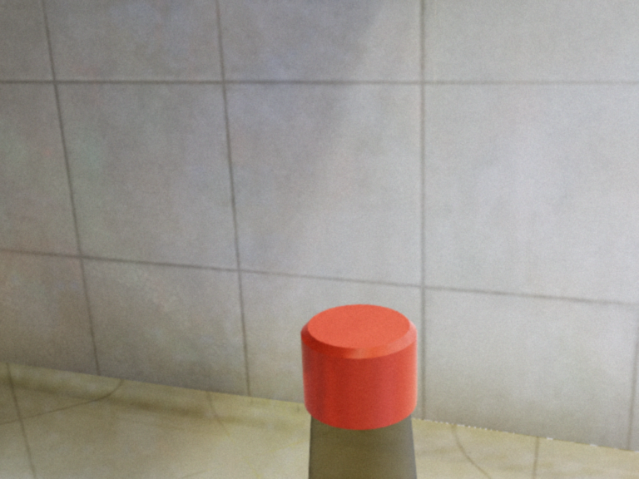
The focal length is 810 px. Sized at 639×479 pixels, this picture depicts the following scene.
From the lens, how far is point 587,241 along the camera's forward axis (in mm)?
397

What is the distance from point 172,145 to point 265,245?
3.05 inches

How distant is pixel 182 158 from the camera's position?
459mm

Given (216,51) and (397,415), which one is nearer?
(397,415)

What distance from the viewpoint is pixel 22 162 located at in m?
0.50

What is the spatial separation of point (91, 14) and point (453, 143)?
0.21m

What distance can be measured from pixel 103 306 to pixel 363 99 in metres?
0.22

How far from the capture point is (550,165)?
0.39 metres

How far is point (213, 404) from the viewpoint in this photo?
0.50 metres

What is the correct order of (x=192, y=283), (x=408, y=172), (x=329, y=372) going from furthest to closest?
(x=192, y=283)
(x=408, y=172)
(x=329, y=372)

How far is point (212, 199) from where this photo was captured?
46.1cm

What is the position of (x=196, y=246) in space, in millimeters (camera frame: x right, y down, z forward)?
(-72, 4, 474)

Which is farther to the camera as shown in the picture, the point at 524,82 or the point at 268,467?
the point at 268,467

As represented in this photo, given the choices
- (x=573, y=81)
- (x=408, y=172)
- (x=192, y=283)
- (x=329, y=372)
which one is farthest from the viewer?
(x=192, y=283)

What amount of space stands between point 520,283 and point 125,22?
9.98 inches

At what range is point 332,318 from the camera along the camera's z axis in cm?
22.7

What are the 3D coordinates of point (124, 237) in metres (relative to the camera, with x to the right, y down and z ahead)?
(-0.118, -0.001, 0.490)

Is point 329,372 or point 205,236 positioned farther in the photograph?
point 205,236

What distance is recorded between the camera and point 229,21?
1.387 feet

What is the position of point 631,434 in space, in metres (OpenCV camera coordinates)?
(0.162, 0.101, 0.422)

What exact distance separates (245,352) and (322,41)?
0.624 ft

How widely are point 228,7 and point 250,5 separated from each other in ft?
0.04

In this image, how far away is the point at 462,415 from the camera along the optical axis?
0.45 m
